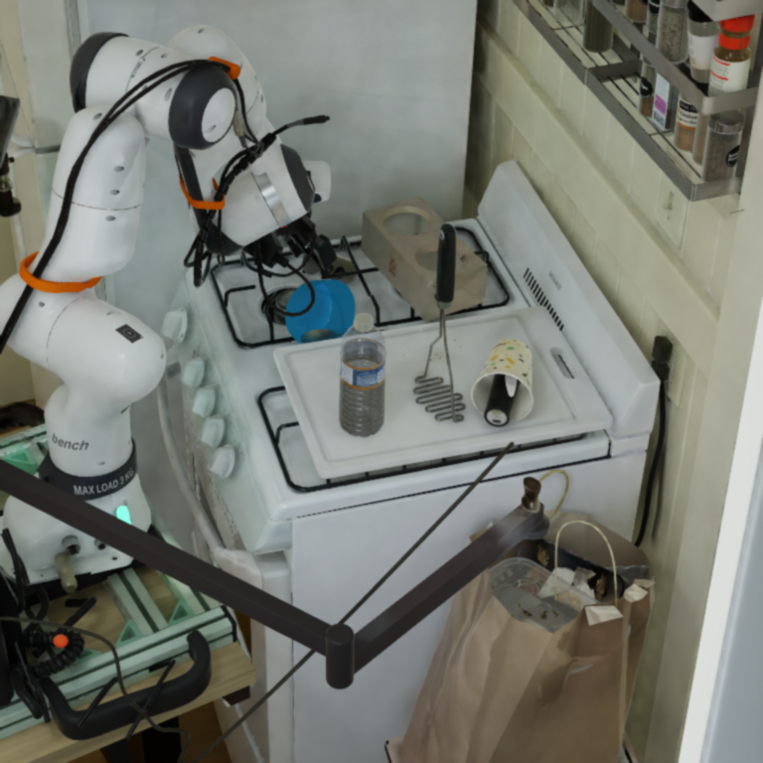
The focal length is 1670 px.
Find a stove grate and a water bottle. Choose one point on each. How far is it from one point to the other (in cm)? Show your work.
Stove grate: at (280, 427), depth ≈ 243.2 cm
Water bottle: at (354, 416), depth ≈ 235.7 cm
Offset across the image ≈ 11.0 cm
Depth offset = 243.2 - 235.7 = 7.5 cm
Total distance = √(offset across the image² + depth offset²) = √(11.0² + 7.5²) = 13.3 cm
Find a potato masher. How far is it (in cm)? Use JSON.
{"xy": [446, 281], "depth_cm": 230.1}
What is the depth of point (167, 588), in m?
2.32
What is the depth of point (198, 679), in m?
2.15
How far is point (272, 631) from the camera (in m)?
2.51
